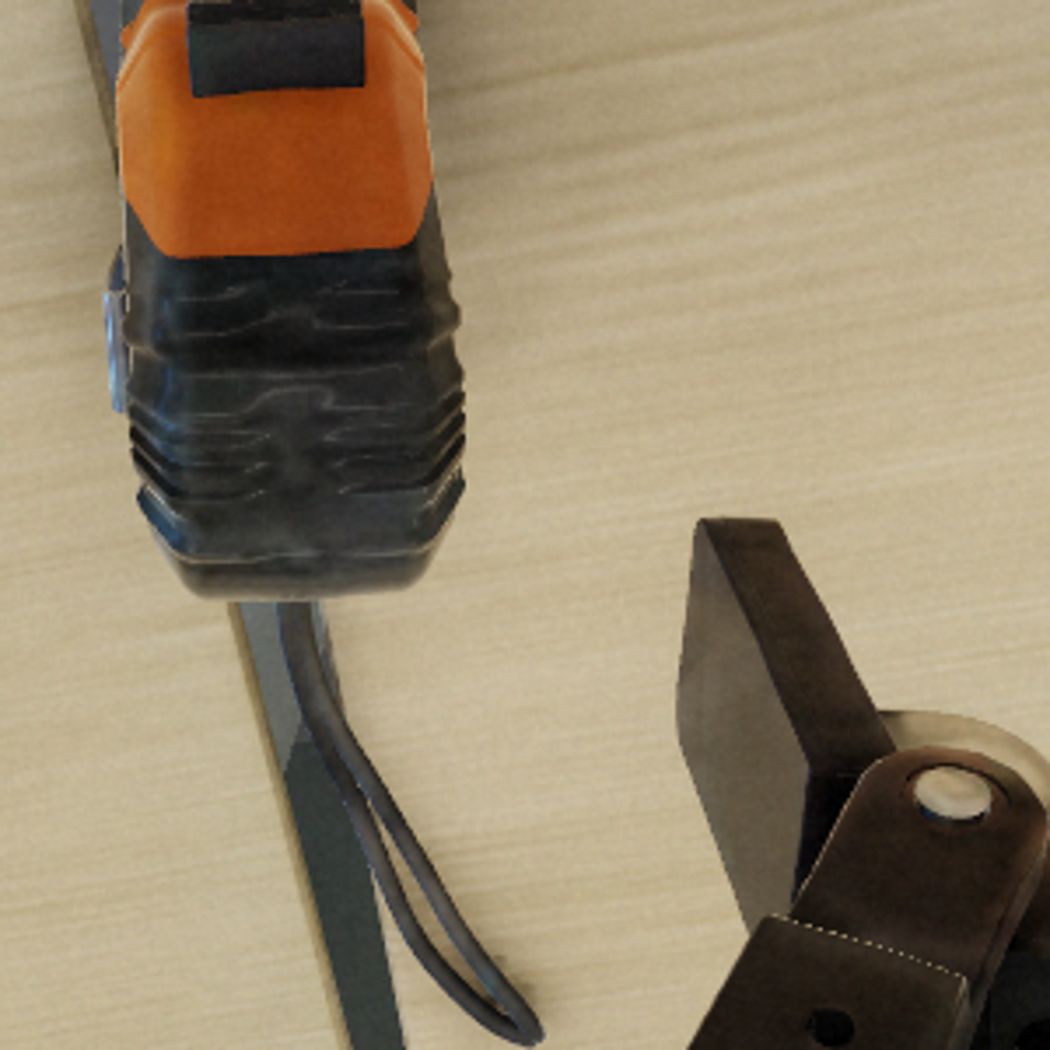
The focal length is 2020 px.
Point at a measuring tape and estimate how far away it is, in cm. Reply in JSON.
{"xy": [309, 148], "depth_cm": 20.4}
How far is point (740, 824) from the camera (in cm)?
15.5
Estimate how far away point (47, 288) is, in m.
0.273
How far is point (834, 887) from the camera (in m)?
0.121
